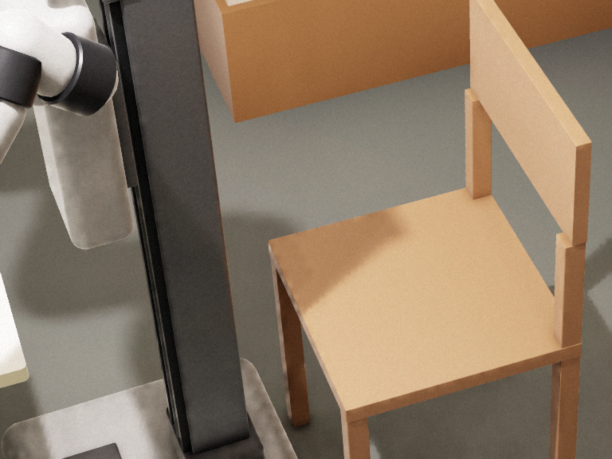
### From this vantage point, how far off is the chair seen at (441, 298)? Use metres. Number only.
3.08

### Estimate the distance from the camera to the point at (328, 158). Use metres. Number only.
4.05

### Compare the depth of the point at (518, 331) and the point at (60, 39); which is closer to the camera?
point at (60, 39)

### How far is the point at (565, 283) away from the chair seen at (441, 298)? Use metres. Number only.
0.27

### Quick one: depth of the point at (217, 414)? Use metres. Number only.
3.05

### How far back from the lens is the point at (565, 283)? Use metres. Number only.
2.88

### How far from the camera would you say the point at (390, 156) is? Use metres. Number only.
4.04

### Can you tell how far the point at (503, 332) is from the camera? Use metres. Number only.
3.01

